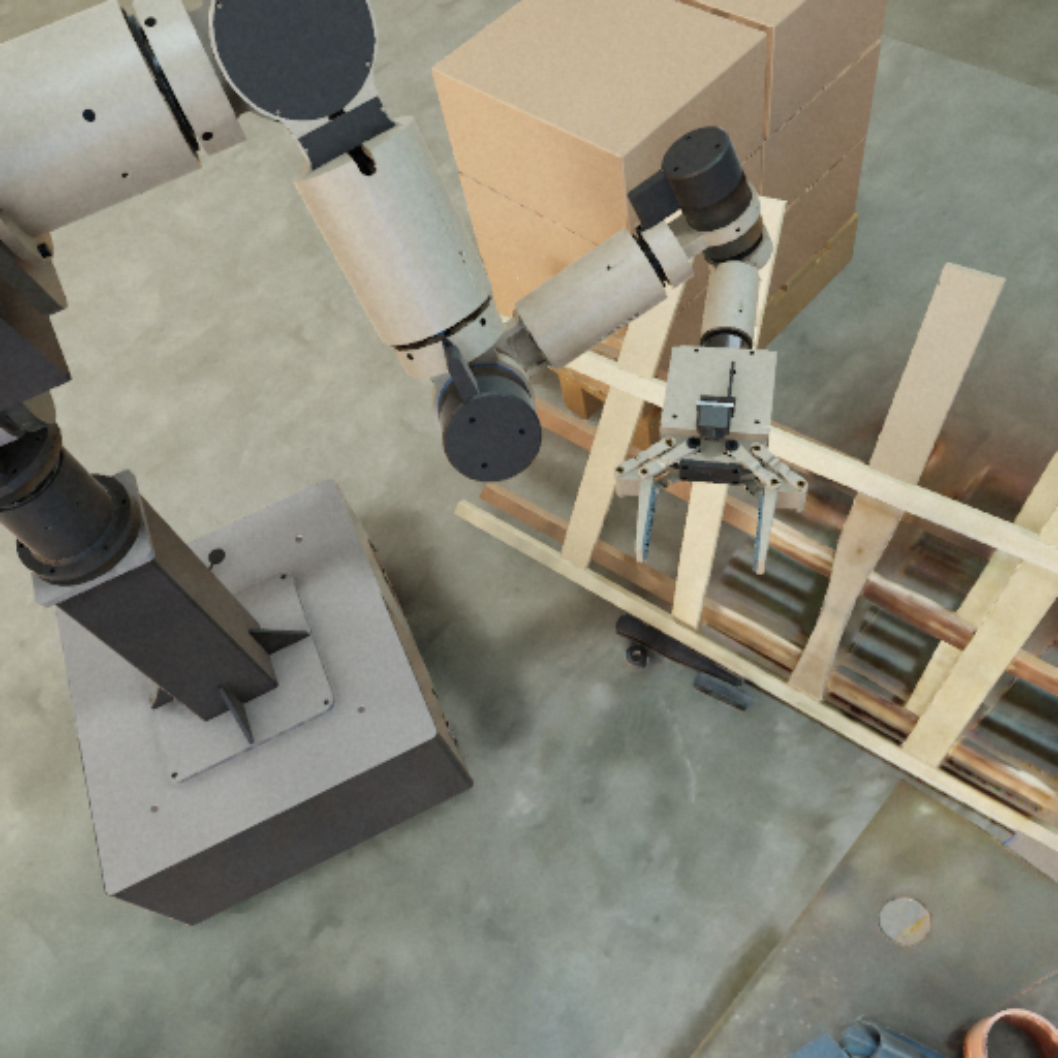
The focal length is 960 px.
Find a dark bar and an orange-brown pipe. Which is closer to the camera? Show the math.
Dark bar: at (647, 633), depth ≈ 165.0 cm
Orange-brown pipe: at (1044, 1032), depth ≈ 60.3 cm
Compare the depths: 60.3 < 165.0
Answer: orange-brown pipe
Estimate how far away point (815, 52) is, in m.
1.49
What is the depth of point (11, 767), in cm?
173.9
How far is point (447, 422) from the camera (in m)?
0.73
